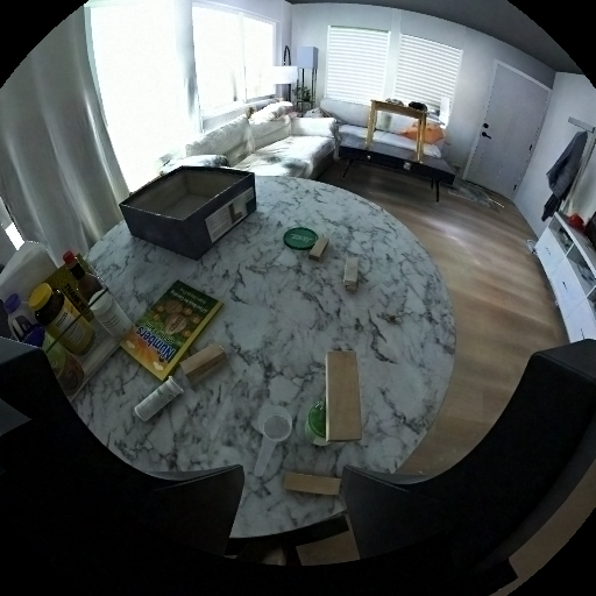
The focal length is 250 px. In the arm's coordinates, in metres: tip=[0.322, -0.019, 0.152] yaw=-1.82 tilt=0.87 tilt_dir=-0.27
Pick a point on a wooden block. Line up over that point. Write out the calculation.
Wooden block: at (338, 373)
Going straight down, the gripper lands at: (293, 471)
Gap right in the picture: about 0.036 m
Gap up in the picture: about 0.078 m
Picture right, in the arm's axes = (cos(yaw), sin(yaw)) = (cos(-1.82), sin(-1.82)) = (-0.247, -0.969)
Picture up, in the arm's axes = (-sin(yaw), cos(yaw)) = (0.969, -0.247)
Move = gap right * picture right + gap up * picture up = 0.036 * (-0.247, -0.969) + 0.078 * (0.969, -0.247) = (0.067, -0.054) m
New position = tip + move = (0.322, -0.019) + (0.067, -0.054) = (0.389, -0.073) m
Length of the move = sqrt(0.067^2 + (-0.054)^2) = 0.086 m
Lined up already (within 0.02 m)? 0.086 >= 0.02, so no
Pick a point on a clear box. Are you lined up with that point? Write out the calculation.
Clear box: at (101, 339)
Going straight down, the gripper lands at: (293, 471)
Gap right in the picture: about -0.353 m
Gap up in the picture: about 0.171 m
Picture right, in the arm's axes = (cos(yaw), sin(yaw)) = (cos(-1.82), sin(-1.82)) = (-0.247, -0.969)
Picture up, in the arm's axes = (-sin(yaw), cos(yaw)) = (0.969, -0.247)
Move = gap right * picture right + gap up * picture up = -0.353 * (-0.247, -0.969) + 0.171 * (0.969, -0.247) = (0.253, 0.300) m
New position = tip + move = (0.322, -0.019) + (0.253, 0.300) = (0.575, 0.281) m
Length of the move = sqrt(0.253^2 + 0.300^2) = 0.392 m
Lined up (within 0.02 m)? 0.392 >= 0.02, so no
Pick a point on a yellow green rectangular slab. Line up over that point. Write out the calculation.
Yellow green rectangular slab: at (174, 325)
Going straight down, the gripper lands at: (293, 471)
Gap right in the picture: about -0.228 m
Gap up in the picture: about 0.238 m
Picture right, in the arm's axes = (cos(yaw), sin(yaw)) = (cos(-1.82), sin(-1.82)) = (-0.247, -0.969)
Picture up, in the arm's axes = (-sin(yaw), cos(yaw)) = (0.969, -0.247)
Move = gap right * picture right + gap up * picture up = -0.228 * (-0.247, -0.969) + 0.238 * (0.969, -0.247) = (0.287, 0.162) m
New position = tip + move = (0.322, -0.019) + (0.287, 0.162) = (0.609, 0.143) m
Length of the move = sqrt(0.287^2 + 0.162^2) = 0.330 m
Lined up already (within 0.02 m)? 0.330 >= 0.02, so no
